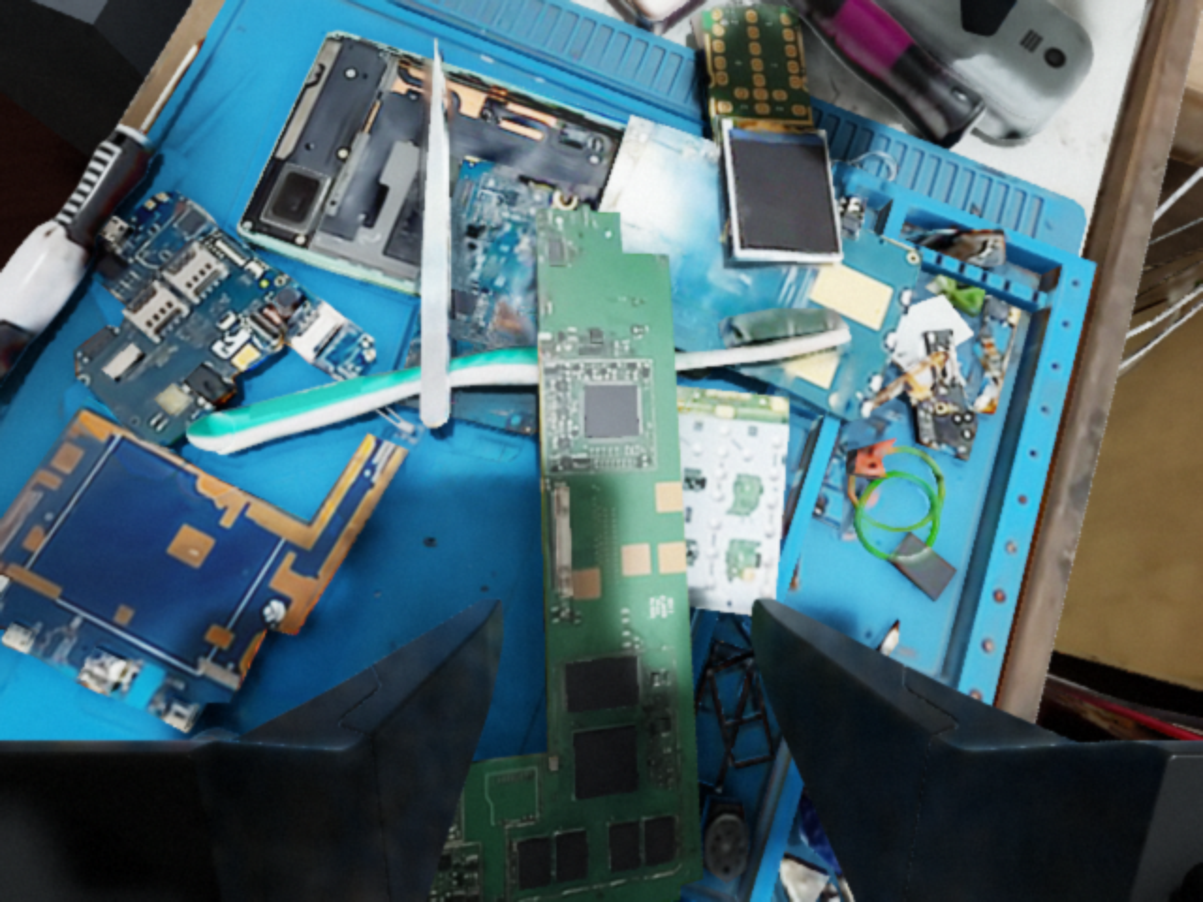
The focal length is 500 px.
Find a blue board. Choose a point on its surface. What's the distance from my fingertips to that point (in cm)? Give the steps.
Where the fingertips would meet: at (627, 622), depth ≈ 11.0 cm
Blue board: at (108, 551), depth ≈ 14.4 cm
Forward = object depth − fingertip depth = 14.4 − 11.0 = 3.4 cm
Right of the fingertips ≈ -14.8 cm
Down from the fingertips ≈ -0.8 cm
Straight-line distance = √(forward² + right² + down²) = √(3.4² + (-14.8)² + (-0.8)²) = 15.2 cm
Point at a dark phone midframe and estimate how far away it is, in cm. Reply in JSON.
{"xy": [329, 185], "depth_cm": 16.0}
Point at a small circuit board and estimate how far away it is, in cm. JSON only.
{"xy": [311, 331], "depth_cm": 15.5}
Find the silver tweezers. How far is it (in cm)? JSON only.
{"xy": [442, 322], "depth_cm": 14.4}
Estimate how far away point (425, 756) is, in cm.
7.1
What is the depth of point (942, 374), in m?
0.167
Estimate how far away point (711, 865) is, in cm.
14.3
